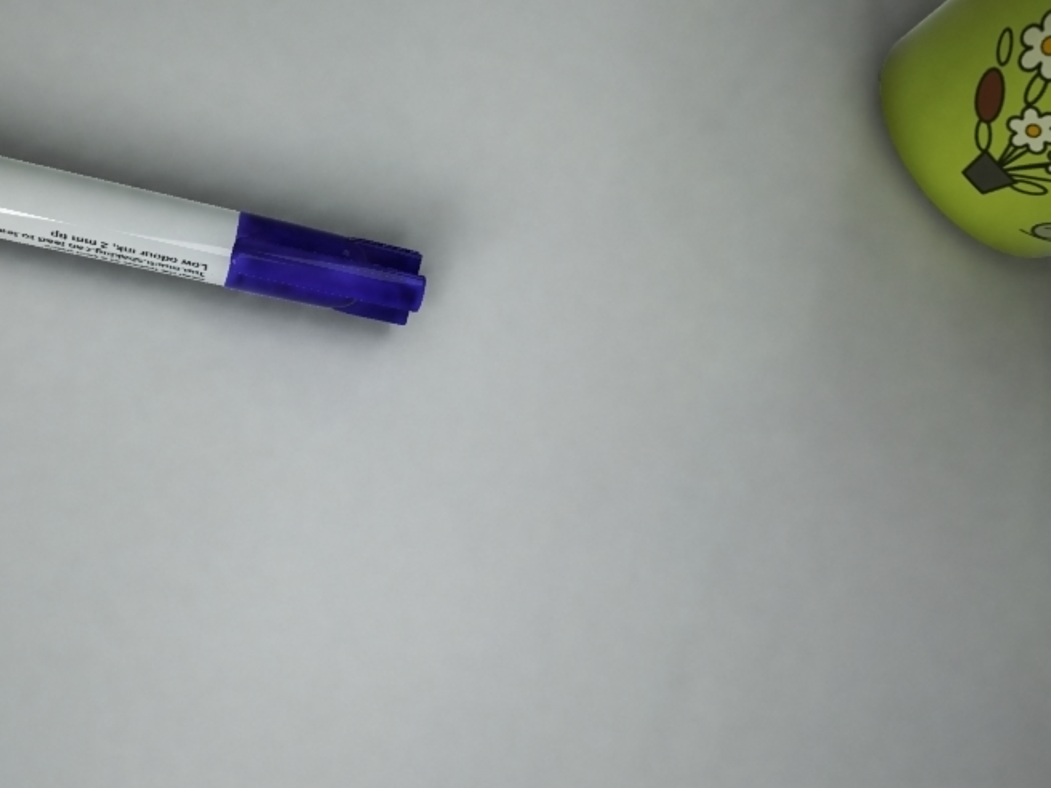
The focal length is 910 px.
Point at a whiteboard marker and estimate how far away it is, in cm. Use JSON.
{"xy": [36, 201], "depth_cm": 16.3}
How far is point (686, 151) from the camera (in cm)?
24.5
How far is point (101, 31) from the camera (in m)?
0.197
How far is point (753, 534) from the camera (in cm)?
20.9
